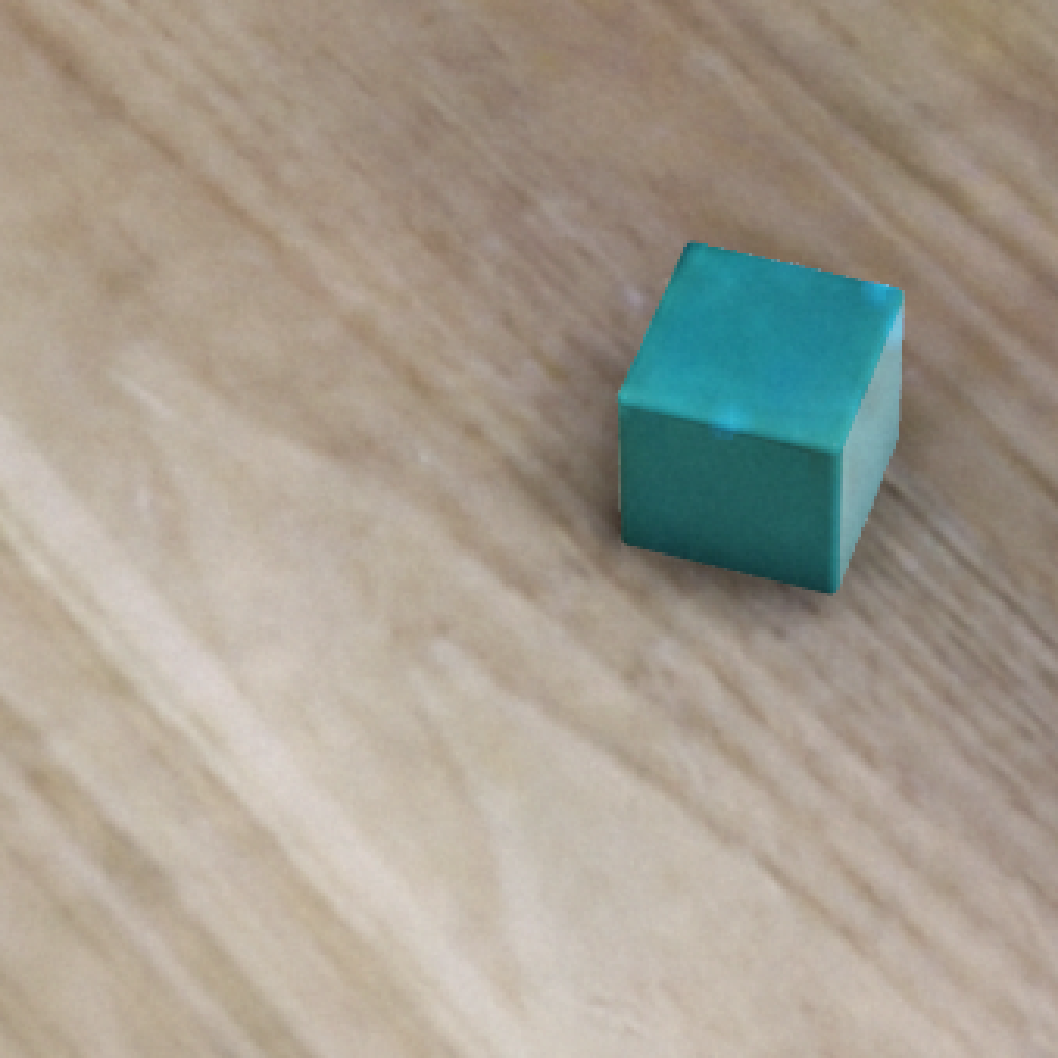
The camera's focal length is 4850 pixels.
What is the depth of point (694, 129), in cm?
60.1
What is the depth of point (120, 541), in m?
0.560
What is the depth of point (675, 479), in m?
0.543
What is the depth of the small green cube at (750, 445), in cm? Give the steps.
Actual size ≈ 3.5 cm
Edges: (721, 567), (794, 265)
Size in pixels = √((794 − 721)² + (567 − 265)²) = 311 px
Distance = focal length × actual size ÷ size in pixels = 4850 × 3.5 ÷ 311 = 54.6 cm
